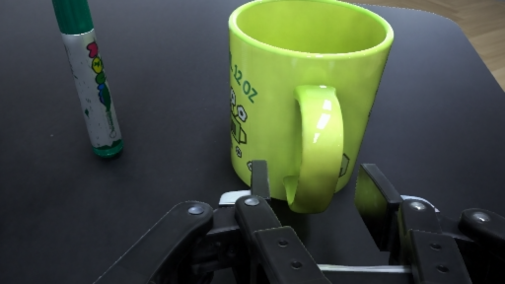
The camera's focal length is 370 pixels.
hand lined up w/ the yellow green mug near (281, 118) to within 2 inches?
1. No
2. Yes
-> 2
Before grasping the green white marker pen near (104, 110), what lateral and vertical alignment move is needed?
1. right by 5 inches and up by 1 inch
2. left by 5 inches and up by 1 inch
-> 2
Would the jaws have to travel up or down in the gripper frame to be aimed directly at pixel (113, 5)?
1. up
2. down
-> 1
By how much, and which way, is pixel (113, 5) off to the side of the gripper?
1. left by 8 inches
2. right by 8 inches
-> 1
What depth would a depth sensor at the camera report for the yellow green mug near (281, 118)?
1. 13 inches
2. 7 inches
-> 2
